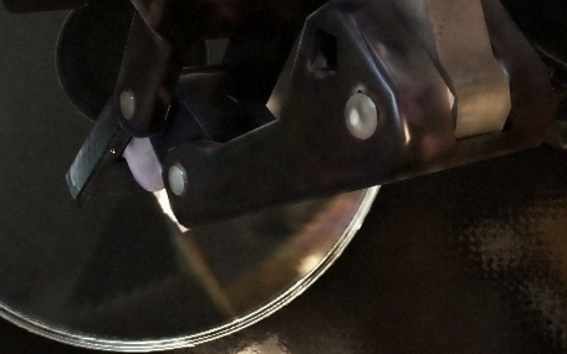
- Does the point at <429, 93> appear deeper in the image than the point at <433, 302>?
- No
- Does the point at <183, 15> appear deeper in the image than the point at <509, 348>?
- No
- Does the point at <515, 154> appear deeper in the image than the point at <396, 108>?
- Yes
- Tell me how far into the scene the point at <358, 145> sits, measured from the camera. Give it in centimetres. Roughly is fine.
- 11 cm
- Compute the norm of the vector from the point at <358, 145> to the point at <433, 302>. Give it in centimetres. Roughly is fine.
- 29 cm
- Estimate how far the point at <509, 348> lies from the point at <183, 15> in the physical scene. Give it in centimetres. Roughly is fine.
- 29 cm
